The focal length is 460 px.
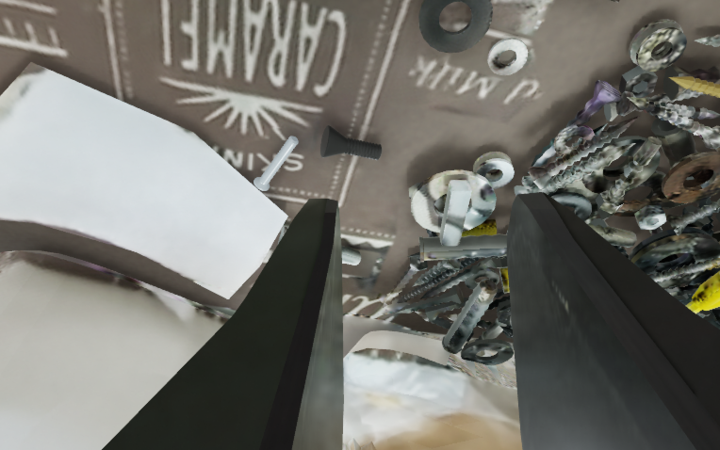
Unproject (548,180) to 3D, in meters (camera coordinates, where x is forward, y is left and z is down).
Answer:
(0.118, -0.050, -0.012)

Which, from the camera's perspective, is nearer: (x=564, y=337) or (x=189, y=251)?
(x=564, y=337)

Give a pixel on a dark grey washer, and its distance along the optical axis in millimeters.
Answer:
(470, 32), 100 millimeters

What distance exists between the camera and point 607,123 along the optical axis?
0.117 m

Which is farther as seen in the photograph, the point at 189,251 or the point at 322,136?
the point at 189,251

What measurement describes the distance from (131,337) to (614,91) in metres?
0.167

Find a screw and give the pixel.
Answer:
[611, 156]

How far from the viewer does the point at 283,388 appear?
0.038 meters

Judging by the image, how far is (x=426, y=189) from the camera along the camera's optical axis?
0.129m

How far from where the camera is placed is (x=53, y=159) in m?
0.129

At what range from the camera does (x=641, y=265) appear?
13.8cm

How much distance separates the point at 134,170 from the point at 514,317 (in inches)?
4.47

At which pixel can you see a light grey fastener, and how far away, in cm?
(285, 152), 12.7 cm

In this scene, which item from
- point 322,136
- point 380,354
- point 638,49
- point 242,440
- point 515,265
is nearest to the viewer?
point 242,440

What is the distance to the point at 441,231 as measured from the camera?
0.447 ft

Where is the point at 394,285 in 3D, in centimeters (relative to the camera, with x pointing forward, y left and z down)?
(17.5, -1.3, 2.3)

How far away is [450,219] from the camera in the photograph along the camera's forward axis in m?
0.129

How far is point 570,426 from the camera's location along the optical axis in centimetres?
5.3

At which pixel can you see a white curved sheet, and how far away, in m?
(122,180), 0.136 m

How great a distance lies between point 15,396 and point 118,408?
0.089ft
